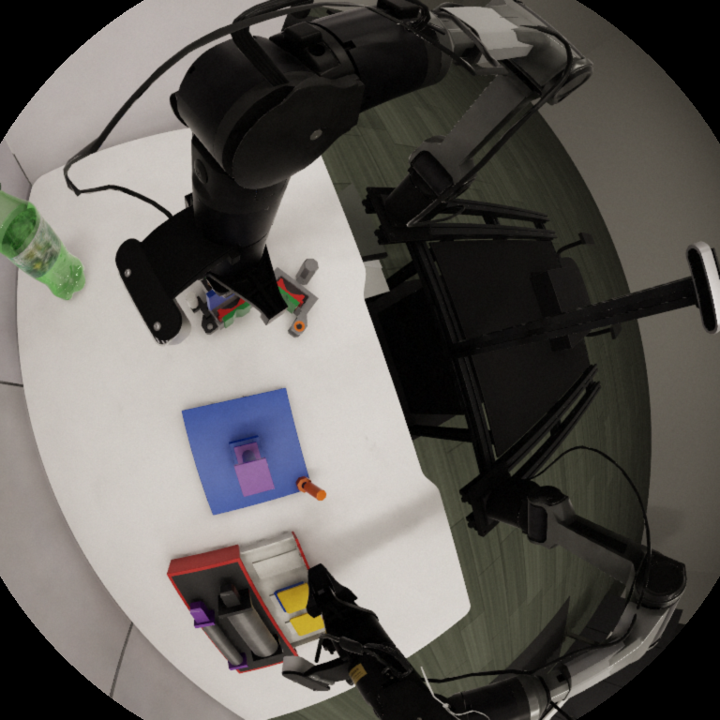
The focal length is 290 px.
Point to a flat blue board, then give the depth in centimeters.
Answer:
(266, 429), 36.2 centimeters

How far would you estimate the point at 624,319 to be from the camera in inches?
9.83

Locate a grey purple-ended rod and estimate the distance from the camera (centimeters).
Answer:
[206,621], 22.8 centimeters

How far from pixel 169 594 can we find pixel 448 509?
4.713 ft

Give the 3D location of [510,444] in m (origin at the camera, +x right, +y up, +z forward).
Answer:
(0.350, -0.198, 0.592)

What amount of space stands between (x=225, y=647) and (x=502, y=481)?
0.572m

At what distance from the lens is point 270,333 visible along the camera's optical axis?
39.4 cm

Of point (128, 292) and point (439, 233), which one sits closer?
point (128, 292)

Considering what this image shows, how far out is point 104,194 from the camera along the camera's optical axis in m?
0.290

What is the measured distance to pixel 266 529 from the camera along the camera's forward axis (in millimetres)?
349

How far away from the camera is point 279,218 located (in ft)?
1.381

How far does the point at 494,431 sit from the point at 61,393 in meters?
0.788

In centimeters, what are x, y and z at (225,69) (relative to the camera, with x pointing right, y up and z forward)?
(-4.9, 10.5, 5.8)

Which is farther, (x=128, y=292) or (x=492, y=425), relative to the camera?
(x=492, y=425)

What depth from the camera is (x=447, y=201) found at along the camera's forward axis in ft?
1.302

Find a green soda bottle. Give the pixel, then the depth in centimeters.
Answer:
(47,262), 17.5 centimeters

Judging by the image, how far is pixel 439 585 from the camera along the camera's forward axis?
453mm

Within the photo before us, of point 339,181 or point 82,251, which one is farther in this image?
point 339,181

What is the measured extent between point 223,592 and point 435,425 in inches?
38.48

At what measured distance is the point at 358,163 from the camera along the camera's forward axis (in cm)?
145.4

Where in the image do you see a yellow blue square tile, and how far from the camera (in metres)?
[292,604], 0.320 metres
